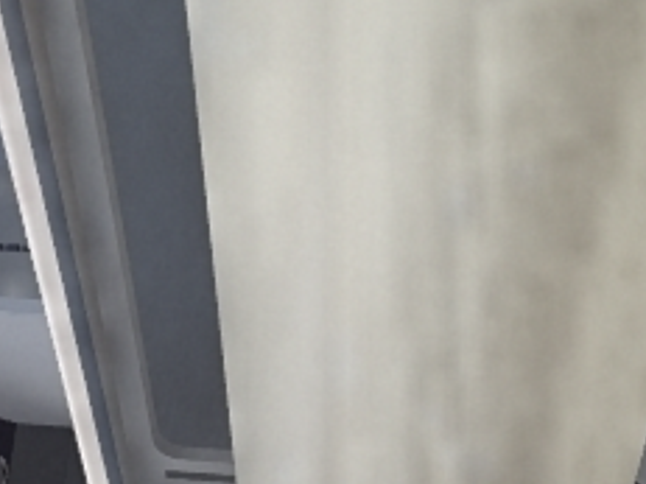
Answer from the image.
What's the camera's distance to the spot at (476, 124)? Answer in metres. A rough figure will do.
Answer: 0.06
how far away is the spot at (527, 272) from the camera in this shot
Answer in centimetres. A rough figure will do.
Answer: 7
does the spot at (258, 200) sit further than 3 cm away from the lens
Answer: Yes.
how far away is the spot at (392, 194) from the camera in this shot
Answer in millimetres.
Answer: 63
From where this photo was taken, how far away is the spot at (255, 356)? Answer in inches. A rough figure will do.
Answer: 3
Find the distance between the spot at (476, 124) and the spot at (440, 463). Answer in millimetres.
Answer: 29
